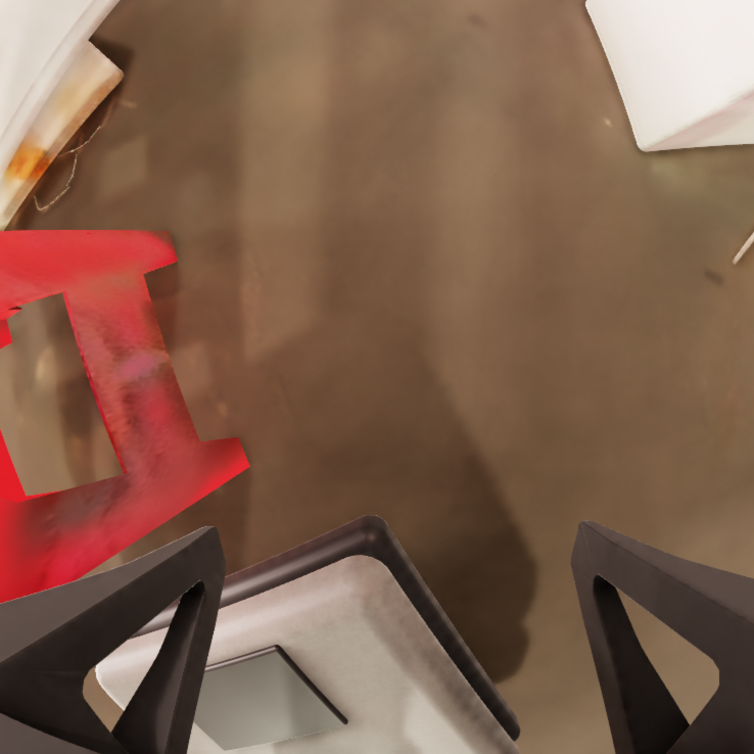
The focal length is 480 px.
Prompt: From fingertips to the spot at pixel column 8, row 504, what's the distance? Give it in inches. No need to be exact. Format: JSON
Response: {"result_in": 11}

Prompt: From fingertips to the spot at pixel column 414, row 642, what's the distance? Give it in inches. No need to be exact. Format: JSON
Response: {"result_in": 17}

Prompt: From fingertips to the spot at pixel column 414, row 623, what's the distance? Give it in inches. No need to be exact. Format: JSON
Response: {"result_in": 17}

